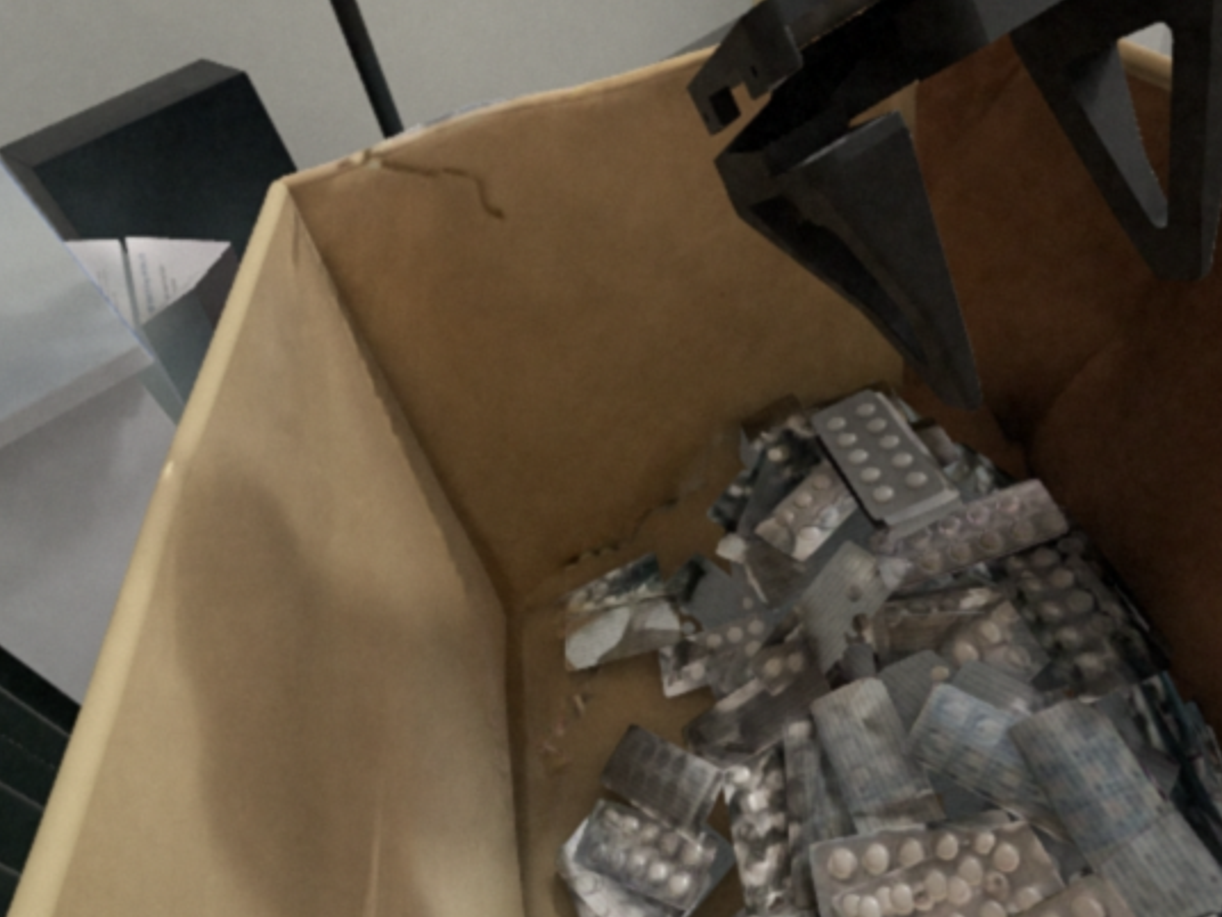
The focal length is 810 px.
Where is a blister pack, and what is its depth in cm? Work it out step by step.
Location: (817, 502)
Endpoints: (776, 547), (842, 481)
Size in pixels = √((842 − 776)² + (547 − 481)²) = 93 px
Physical size ≈ 4.8 cm
Distance from the camera = focal length × physical size ÷ size in pixels = 810 × 4.8 ÷ 93 = 41.8 cm
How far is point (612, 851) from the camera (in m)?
0.403
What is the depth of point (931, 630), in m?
0.357
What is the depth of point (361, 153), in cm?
35.2
